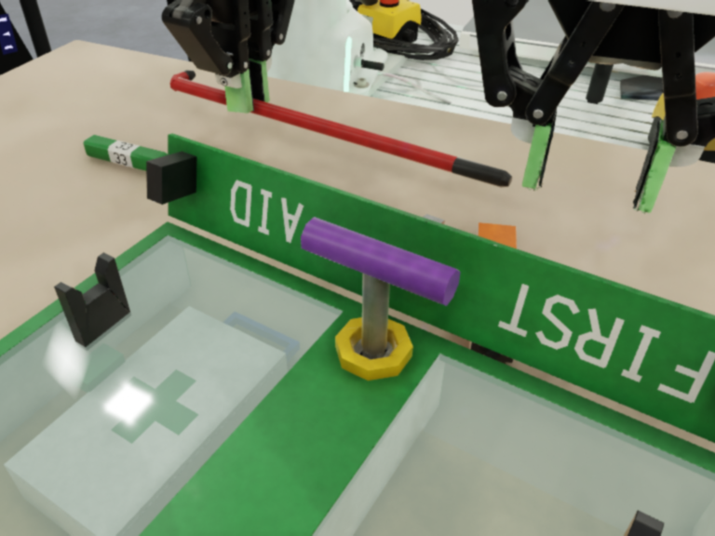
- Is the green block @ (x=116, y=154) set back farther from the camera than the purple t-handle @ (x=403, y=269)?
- yep
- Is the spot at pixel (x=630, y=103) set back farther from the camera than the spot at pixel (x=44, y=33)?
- nope
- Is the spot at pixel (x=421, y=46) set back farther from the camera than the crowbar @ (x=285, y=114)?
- yep
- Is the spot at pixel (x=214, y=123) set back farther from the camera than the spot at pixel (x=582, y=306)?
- yep
